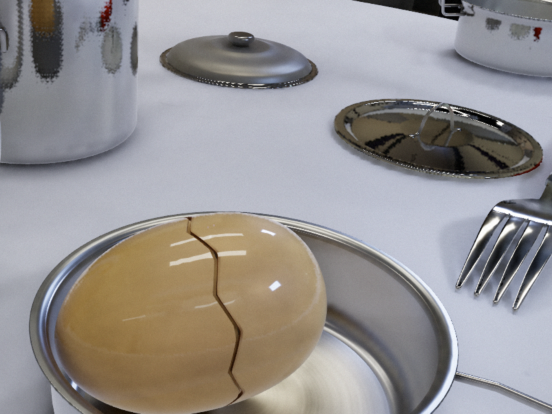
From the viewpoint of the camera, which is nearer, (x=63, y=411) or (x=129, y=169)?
(x=63, y=411)

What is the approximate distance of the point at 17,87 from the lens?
278 millimetres

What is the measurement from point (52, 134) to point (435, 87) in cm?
24.4

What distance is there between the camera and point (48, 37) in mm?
273

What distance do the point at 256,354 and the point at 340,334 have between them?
0.059 m

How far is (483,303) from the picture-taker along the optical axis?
240mm

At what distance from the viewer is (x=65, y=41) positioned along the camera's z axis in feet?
0.909

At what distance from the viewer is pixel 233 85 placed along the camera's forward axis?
1.344ft

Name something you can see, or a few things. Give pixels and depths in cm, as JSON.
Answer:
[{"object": "steel lid", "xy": [213, 53], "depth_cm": 43.0}, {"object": "brown egg", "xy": [131, 304], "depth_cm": 15.4}]

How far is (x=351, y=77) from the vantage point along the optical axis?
1.474 ft

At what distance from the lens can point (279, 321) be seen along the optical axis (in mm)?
162

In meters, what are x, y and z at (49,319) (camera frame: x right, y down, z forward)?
(-0.051, 0.026, 0.169)

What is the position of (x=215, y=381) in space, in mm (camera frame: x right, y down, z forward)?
(-13, 37, 159)

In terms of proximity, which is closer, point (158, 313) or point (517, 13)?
point (158, 313)

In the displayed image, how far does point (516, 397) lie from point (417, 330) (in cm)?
3.4

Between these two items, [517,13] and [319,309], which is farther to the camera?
[517,13]

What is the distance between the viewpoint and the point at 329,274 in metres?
0.217

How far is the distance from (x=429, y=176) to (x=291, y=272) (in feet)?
0.573
